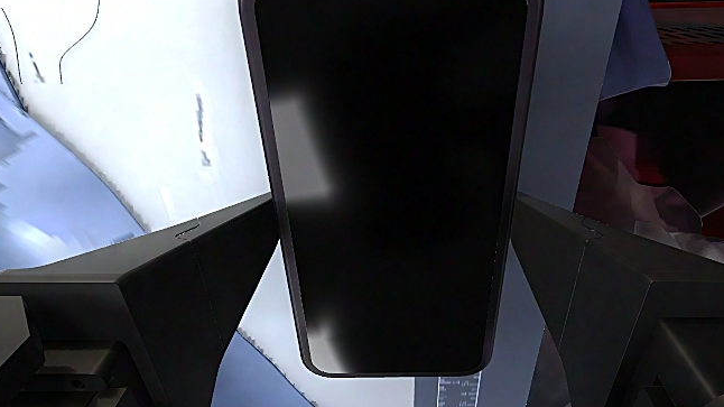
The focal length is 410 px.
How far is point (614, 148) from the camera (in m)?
0.600
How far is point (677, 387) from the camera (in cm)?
7.0
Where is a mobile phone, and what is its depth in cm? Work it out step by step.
Location: (373, 247)
Endpoints: (266, 166), (521, 166)
Apparent span = 521 − 266 = 255 px
Real span ≈ 7.9 cm
Depth = focal length × real span ÷ apparent span = 410 × 7.9 ÷ 255 = 12.7 cm
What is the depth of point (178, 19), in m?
0.141
